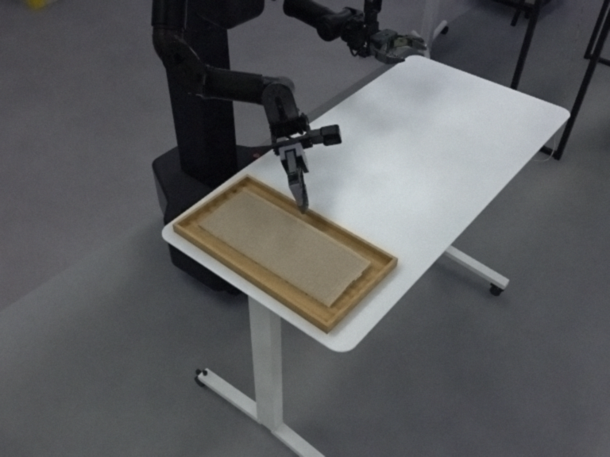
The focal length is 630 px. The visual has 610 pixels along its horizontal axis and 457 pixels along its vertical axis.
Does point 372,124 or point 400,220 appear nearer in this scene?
point 400,220

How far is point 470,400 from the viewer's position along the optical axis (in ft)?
6.942

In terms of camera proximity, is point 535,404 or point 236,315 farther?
point 236,315

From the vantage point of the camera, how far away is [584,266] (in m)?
2.583

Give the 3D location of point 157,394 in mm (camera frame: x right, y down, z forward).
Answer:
(-489, 552, 2098)

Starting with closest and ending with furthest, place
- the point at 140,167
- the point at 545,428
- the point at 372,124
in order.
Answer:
the point at 372,124
the point at 545,428
the point at 140,167

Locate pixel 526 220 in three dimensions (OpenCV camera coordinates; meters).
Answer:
(0.977, -0.037, 2.782)

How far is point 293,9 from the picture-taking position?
6.679 feet

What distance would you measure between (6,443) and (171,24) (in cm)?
137.3

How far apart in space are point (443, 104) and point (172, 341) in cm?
123.6

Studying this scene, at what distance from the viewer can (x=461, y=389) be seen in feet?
7.035

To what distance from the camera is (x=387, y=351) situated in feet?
7.388

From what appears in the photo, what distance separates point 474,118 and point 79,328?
60.94 inches

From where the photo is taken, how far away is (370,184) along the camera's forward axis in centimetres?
168.8

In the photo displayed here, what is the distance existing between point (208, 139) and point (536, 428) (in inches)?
57.93

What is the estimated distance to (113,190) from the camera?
2.846m

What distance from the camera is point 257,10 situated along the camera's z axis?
187.5 cm
